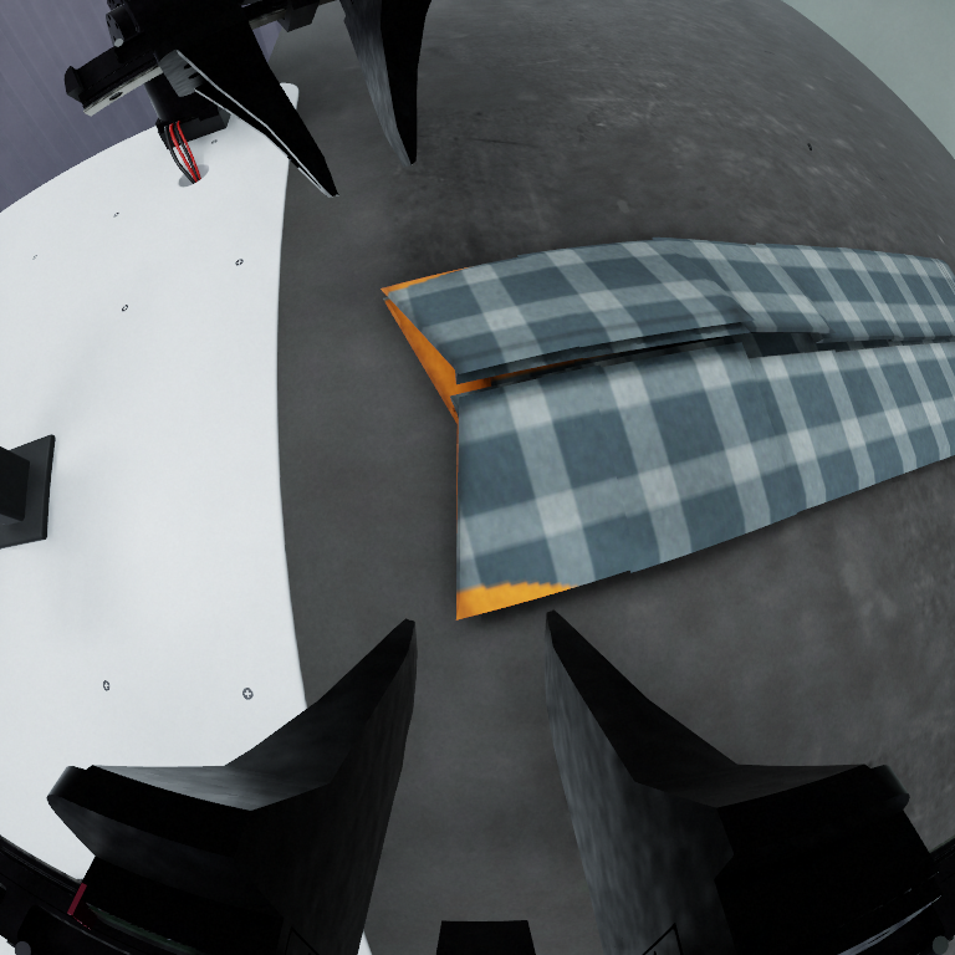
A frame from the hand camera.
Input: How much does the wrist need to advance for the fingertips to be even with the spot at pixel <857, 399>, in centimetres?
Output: 10.5 cm
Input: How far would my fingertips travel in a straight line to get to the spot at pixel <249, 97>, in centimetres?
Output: 18.3 cm
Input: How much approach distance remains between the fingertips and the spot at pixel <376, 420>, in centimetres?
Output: 10.7 cm
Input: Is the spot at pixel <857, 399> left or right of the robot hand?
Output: right
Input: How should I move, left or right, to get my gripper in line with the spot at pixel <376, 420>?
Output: left
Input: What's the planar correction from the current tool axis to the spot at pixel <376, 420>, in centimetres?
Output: left: 4.4 cm, then up: 2.8 cm
